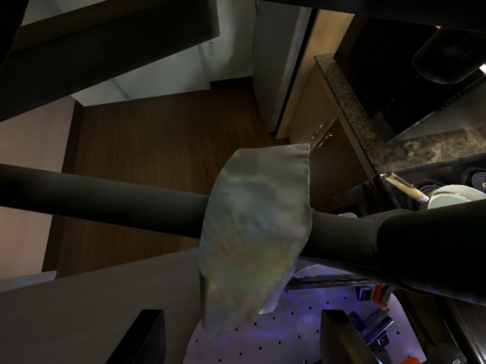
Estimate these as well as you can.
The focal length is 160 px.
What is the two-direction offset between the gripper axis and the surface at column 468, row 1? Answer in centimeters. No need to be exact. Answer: 9 right, 13 up
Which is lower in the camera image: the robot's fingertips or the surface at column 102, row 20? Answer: the robot's fingertips
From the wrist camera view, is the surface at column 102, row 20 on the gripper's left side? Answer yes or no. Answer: yes
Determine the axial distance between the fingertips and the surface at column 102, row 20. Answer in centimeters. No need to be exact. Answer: 2
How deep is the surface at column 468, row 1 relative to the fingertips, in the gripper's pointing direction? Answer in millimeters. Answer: 11
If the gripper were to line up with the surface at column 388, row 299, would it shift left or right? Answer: right
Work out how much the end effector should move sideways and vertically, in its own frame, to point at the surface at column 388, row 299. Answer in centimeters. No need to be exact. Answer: 30 right, 21 down
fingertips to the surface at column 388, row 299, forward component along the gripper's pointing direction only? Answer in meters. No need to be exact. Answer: 0.24
